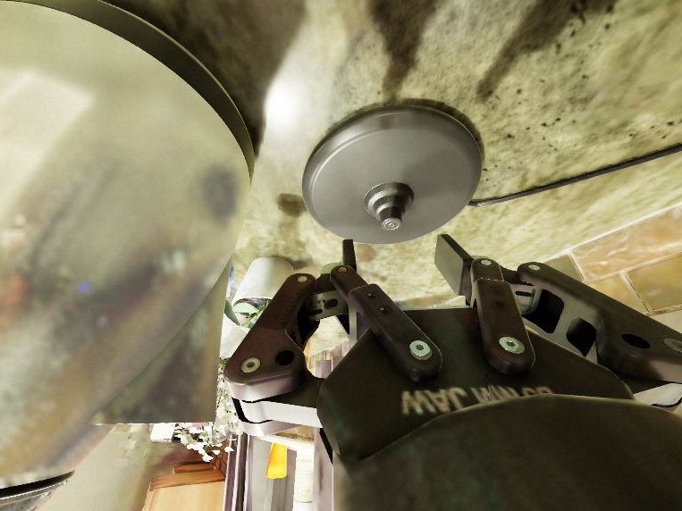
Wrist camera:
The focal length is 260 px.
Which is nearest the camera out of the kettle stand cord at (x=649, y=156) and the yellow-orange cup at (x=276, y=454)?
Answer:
The kettle stand cord is closest.
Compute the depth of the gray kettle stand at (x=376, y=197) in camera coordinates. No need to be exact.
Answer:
About 0.23 m from the camera.
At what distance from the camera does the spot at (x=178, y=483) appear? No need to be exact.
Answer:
It's about 1.37 m away.
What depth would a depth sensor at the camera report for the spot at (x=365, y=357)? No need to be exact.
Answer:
It's 0.08 m away.
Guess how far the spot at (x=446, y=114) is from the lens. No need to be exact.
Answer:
Estimated at 0.18 m.
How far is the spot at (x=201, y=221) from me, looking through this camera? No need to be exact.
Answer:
0.13 m or so.
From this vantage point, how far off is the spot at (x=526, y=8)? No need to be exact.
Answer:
Roughly 0.14 m.
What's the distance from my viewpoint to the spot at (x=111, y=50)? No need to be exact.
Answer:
About 0.11 m from the camera.
